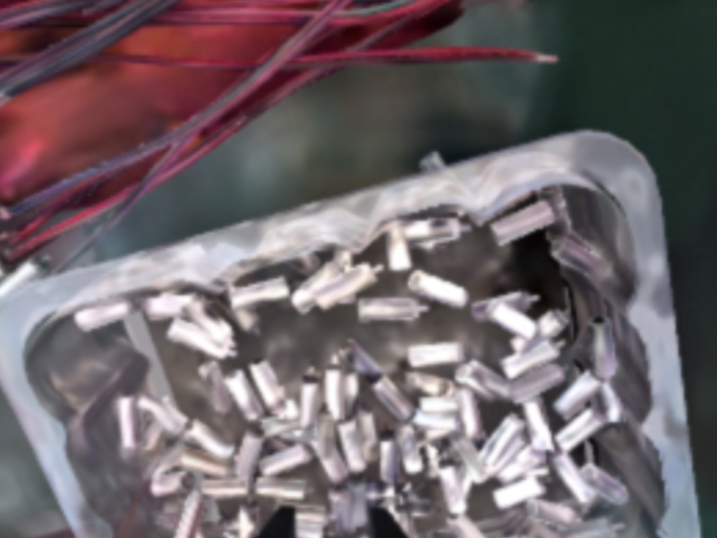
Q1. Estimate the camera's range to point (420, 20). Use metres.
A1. 0.141 metres

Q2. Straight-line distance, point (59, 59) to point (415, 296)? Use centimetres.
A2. 9.7 centimetres

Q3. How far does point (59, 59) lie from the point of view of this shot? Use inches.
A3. 4.9 inches

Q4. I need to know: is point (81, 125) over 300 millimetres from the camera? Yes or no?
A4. no

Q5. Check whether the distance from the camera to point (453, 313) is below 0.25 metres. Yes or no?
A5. yes

